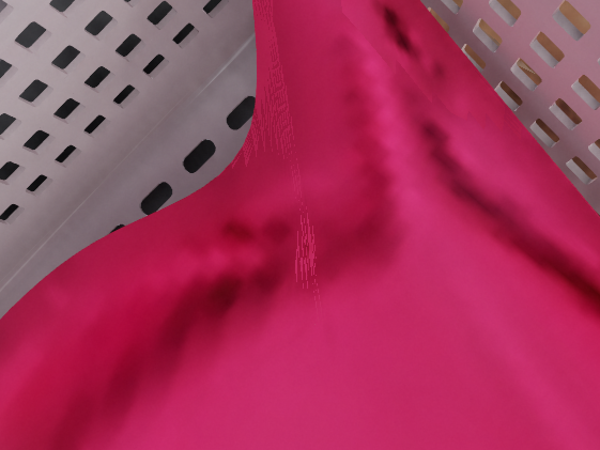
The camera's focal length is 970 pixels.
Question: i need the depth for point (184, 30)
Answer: 25.5 cm

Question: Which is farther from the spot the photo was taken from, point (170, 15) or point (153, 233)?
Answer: point (170, 15)

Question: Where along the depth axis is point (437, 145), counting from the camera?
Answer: 16.9 cm

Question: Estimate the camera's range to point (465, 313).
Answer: 16.9 cm

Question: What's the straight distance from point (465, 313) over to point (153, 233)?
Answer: 6.1 cm

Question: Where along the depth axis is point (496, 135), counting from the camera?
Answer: 17.7 cm

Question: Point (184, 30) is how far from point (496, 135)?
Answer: 10.7 cm

